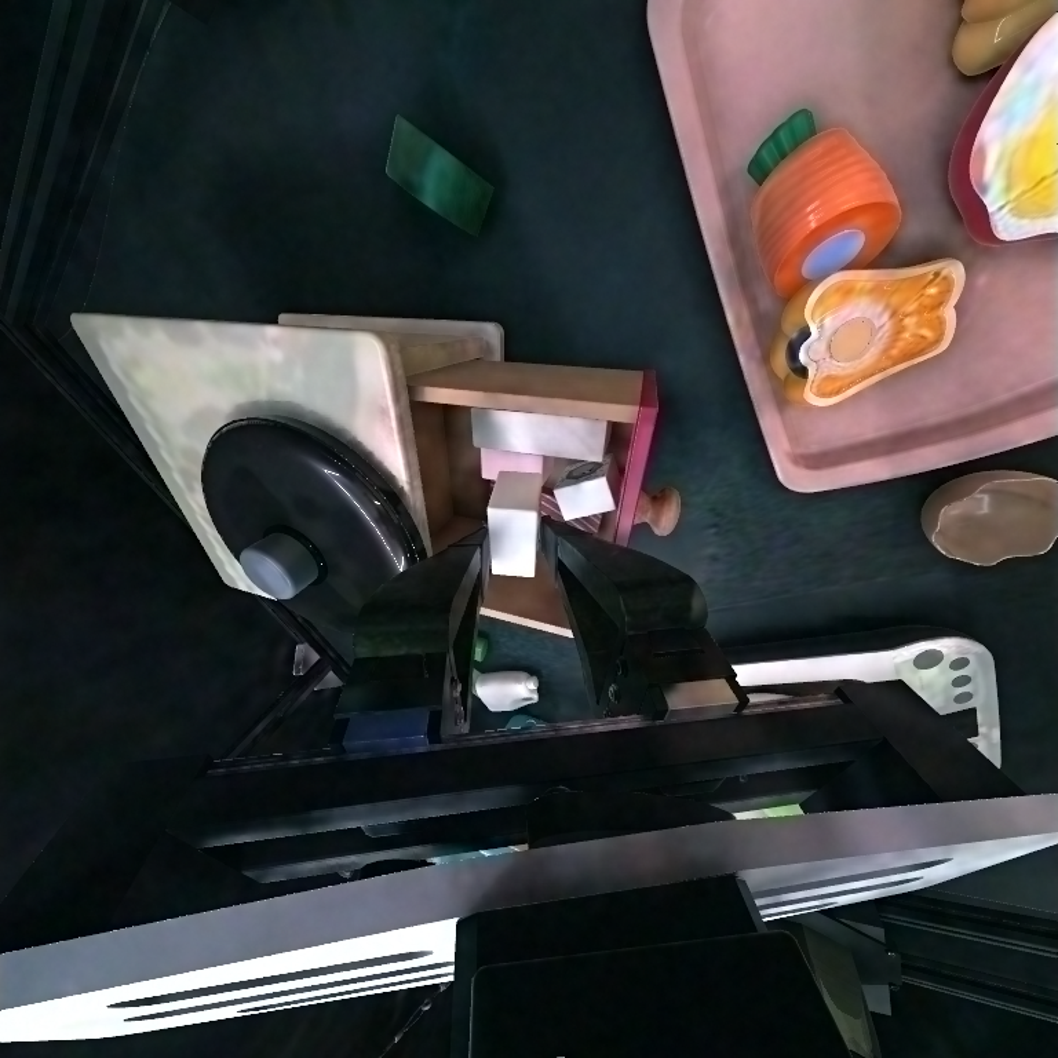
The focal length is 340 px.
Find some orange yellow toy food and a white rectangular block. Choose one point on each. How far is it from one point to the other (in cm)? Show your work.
Orange yellow toy food: at (820, 342), depth ≈ 13.5 cm
White rectangular block: at (514, 518), depth ≈ 12.9 cm
Gap across the image ≈ 14.0 cm
Depth gap = 13.5 - 12.9 = 0.6 cm
Straight-line distance = √(gap across the image² + depth gap²) = √(14.0² + 0.6²) = 14.0 cm
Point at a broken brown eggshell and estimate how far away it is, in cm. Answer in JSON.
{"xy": [952, 517], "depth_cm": 17.3}
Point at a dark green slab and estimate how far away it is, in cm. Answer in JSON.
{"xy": [447, 178], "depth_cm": 14.2}
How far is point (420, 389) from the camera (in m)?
0.12
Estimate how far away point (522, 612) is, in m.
0.17
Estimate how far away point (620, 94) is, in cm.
13.7
